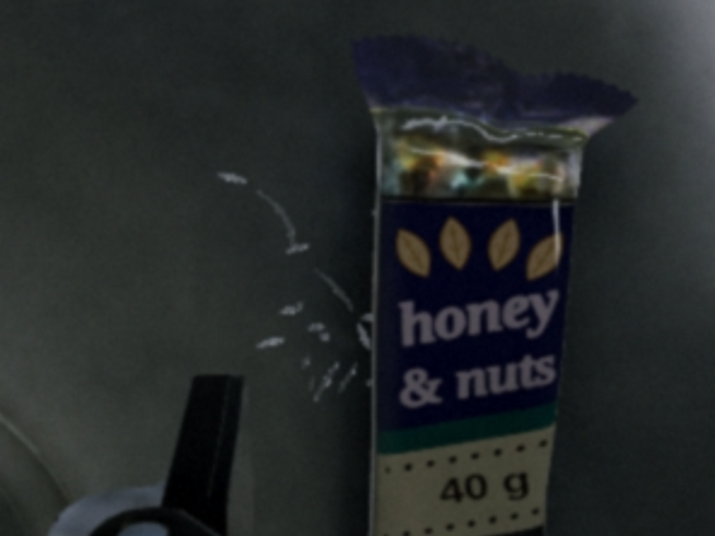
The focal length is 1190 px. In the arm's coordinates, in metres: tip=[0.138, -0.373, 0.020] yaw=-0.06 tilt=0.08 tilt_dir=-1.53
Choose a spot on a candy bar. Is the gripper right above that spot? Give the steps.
Candy bar: at (481, 177)
Going straight down, the gripper lands at: (516, 306)
Gap right in the image ≈ -0.006 m
Gap up in the image ≈ 0.023 m
Image right, in the arm's axes = (cos(yaw), sin(yaw)) = (cos(-0.06), sin(-0.06)) = (0.998, -0.060)
Image up, in the arm's axes = (-sin(yaw), cos(yaw)) = (0.060, 0.998)
Move = gap right × image right + gap up × image up = -0.006 × (0.998, -0.060) + 0.023 × (0.060, 0.998) = (-0.005, 0.023) m
Goal = tip + move = (0.138, -0.373) + (-0.005, 0.023) = (0.133, -0.350) m
Length of the move = √((-0.005)² + 0.023²) = 0.024 m
Lined up (within 0.02 m)? 0.024 ≥ 0.02, so no
